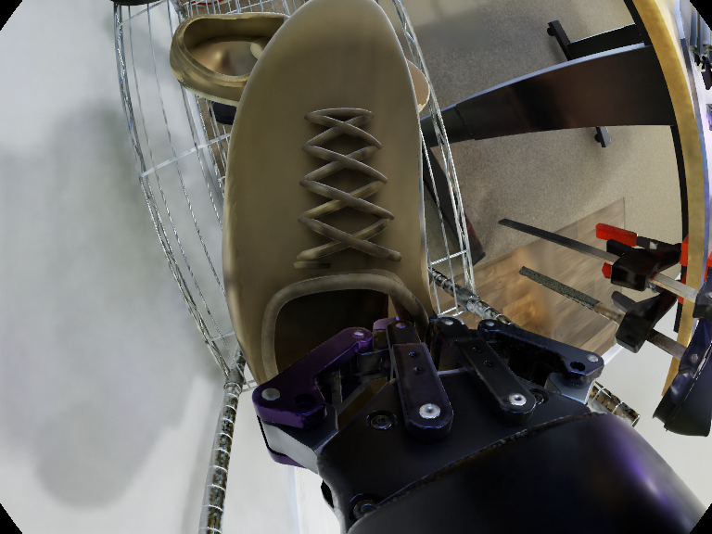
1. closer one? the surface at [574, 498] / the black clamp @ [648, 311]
The surface at [574, 498]
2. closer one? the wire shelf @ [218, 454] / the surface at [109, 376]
The surface at [109, 376]
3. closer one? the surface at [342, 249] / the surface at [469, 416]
The surface at [469, 416]
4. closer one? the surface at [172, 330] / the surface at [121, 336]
The surface at [121, 336]
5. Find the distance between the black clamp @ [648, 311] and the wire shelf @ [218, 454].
52.7 centimetres
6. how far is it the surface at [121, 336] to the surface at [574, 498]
34.3 centimetres
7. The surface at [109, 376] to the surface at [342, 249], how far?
25.8 centimetres
